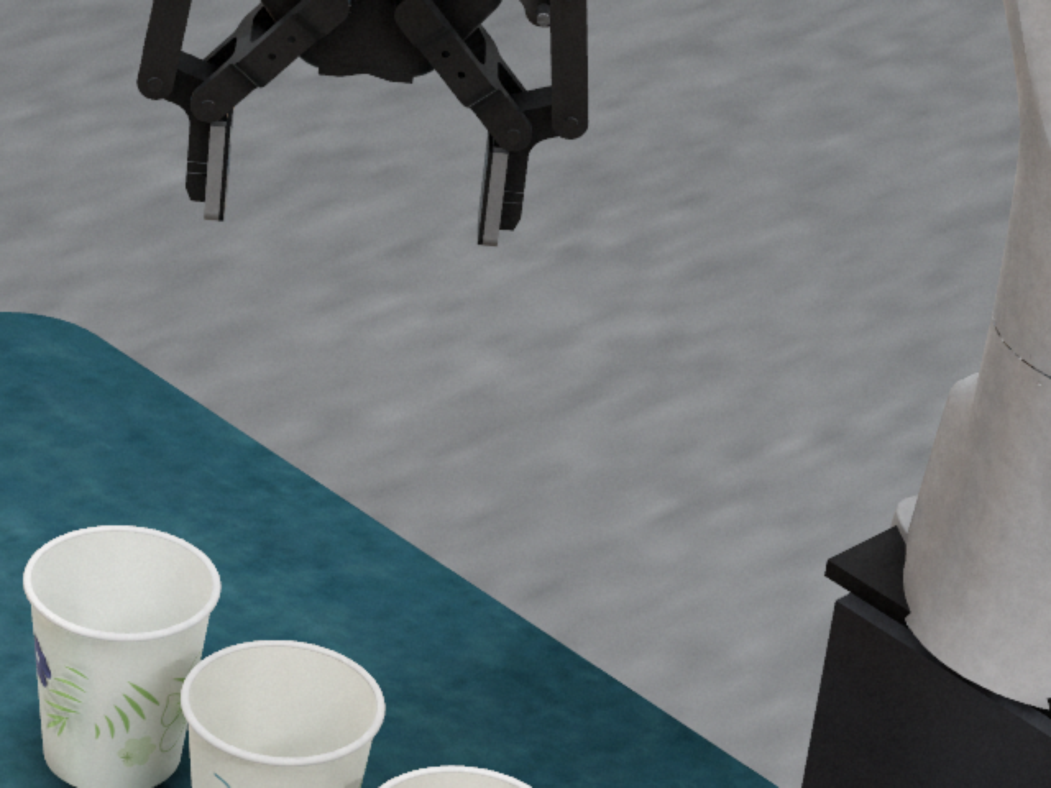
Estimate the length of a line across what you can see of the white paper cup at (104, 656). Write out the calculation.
Physical size ≈ 6.1 cm
Edge pixels: (36, 656), (199, 656)
Size in pixels = 199 - 36 = 163 px
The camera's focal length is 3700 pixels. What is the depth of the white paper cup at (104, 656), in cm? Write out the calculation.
Distance from the camera = focal length * physical size / size in pixels = 3700 * 6.1 / 163 = 138.5 cm
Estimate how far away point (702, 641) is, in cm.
278.3
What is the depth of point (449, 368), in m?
3.079
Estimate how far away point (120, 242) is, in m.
3.200
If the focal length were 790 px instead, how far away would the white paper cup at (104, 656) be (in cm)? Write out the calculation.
Distance from the camera = focal length * physical size / size in pixels = 790 * 6.1 / 163 = 29.6 cm
